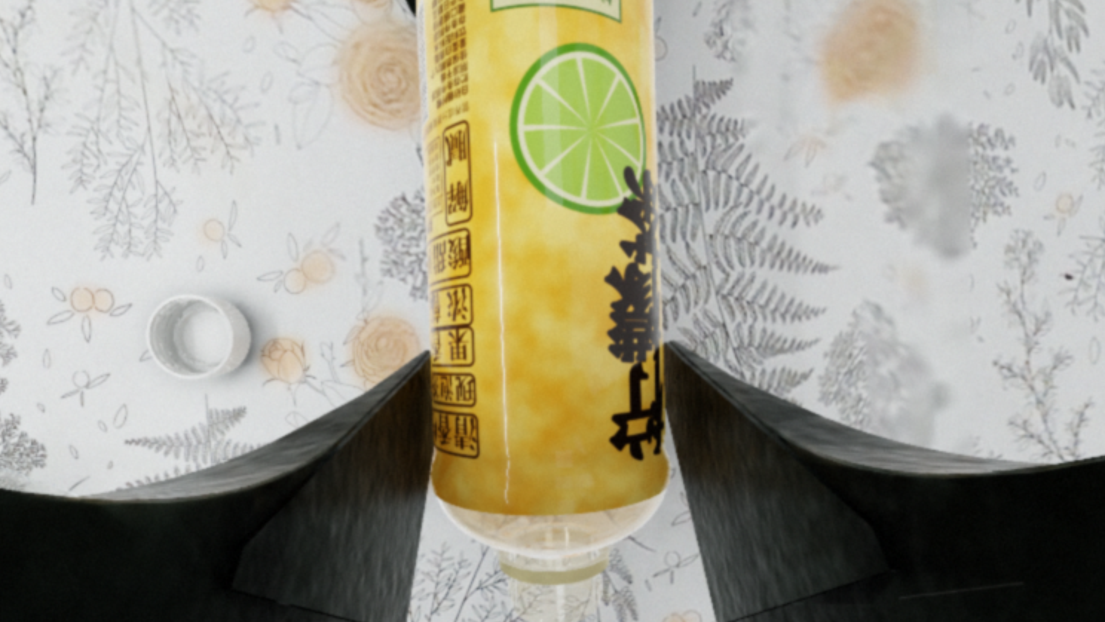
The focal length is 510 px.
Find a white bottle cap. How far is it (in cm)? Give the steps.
Pixel: (217, 325)
Opposite edges: (190, 379), (204, 297)
Size in the image = √((204 − 190)² + (379 − 297)²) = 83 px
Actual size ≈ 3.2 cm
Distance = focal length × actual size ÷ size in the image = 510 × 3.2 ÷ 83 = 19.7 cm
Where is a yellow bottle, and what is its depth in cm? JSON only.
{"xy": [588, 337], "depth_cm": 10.8}
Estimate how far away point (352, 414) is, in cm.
9.4
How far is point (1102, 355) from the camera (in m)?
0.219
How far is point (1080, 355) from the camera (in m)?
0.219
